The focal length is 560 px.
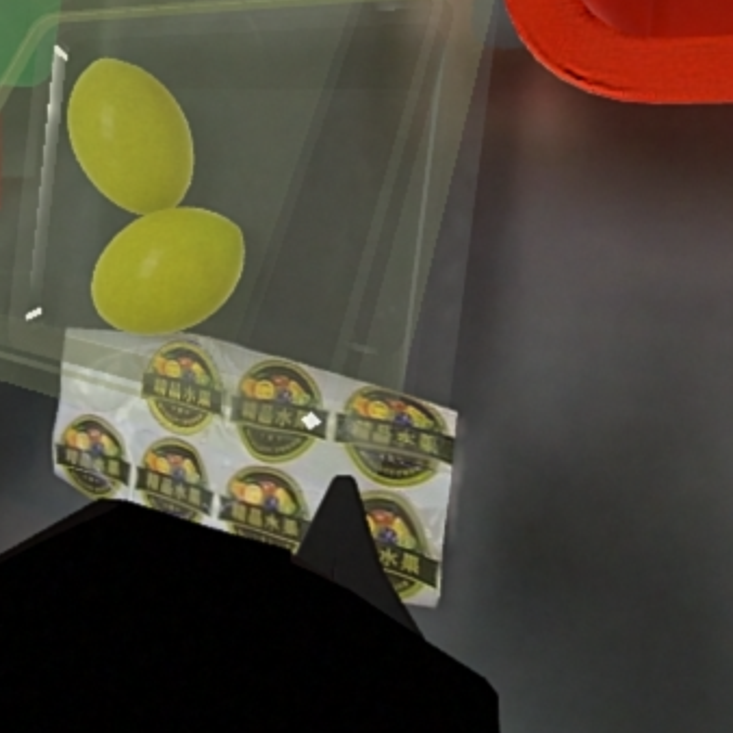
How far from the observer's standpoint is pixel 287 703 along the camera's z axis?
0.068 feet

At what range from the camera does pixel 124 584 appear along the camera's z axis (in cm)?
1.8

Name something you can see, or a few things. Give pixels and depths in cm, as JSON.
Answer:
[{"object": "clear plastic box", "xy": [137, 146], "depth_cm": 14.7}]

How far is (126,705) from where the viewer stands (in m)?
0.021

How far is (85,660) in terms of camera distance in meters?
0.020

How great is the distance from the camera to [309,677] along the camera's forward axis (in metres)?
0.021

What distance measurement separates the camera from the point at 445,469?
0.824 feet

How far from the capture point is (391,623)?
0.018 metres

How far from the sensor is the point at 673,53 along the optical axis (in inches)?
4.17
